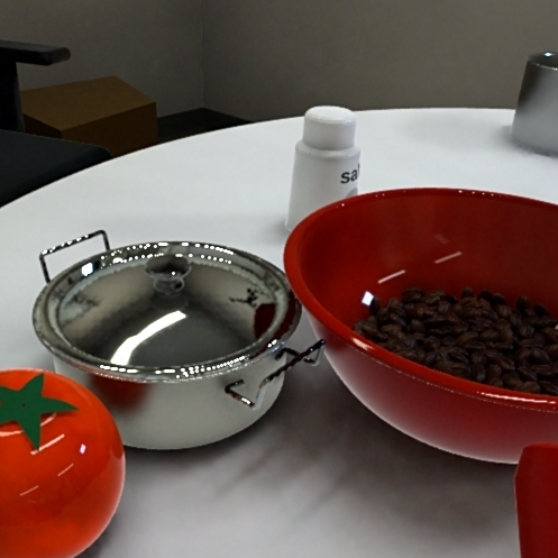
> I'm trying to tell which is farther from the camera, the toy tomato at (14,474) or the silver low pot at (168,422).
Probably the silver low pot.
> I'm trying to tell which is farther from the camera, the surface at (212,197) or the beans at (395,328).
Probably the surface at (212,197).
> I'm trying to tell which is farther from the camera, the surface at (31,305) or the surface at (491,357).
Probably the surface at (31,305).
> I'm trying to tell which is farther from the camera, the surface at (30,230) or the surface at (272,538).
Probably the surface at (30,230).
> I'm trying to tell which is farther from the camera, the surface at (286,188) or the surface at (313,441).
Probably the surface at (286,188).
